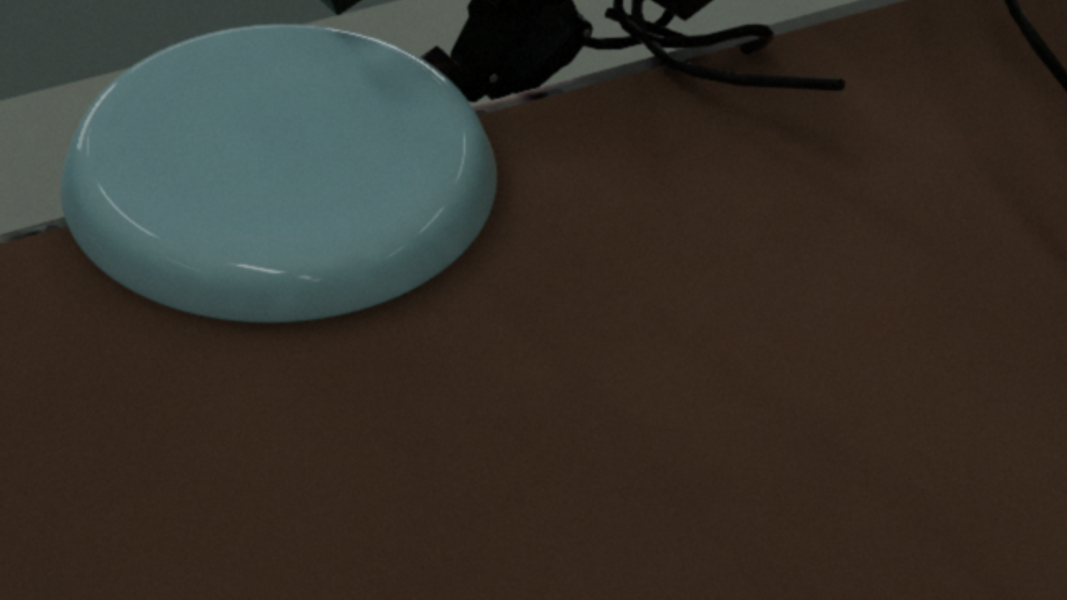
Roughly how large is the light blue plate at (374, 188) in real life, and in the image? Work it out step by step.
Actual size: about 17.8 cm
Edges: (62, 173), (496, 173)
Size in pixels = 496 - 62 = 434 px
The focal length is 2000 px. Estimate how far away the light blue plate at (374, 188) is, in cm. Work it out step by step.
Distance = focal length * actual size / size in pixels = 2000 * 17.8 / 434 = 82.0 cm
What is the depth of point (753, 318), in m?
0.813
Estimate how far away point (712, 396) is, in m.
0.780
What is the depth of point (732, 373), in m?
0.789
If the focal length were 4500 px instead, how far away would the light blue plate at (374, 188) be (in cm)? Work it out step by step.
Distance = focal length * actual size / size in pixels = 4500 * 17.8 / 434 = 184.6 cm
